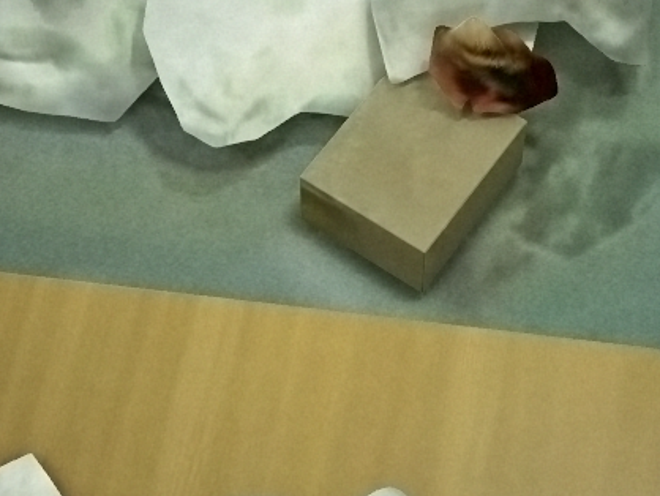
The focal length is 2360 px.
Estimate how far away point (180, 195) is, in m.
1.517
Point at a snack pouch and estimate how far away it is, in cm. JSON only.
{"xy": [498, 62], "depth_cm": 146.6}
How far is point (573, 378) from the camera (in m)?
1.129
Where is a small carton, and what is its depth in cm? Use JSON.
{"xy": [447, 171], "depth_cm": 147.6}
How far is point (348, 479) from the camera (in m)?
1.089
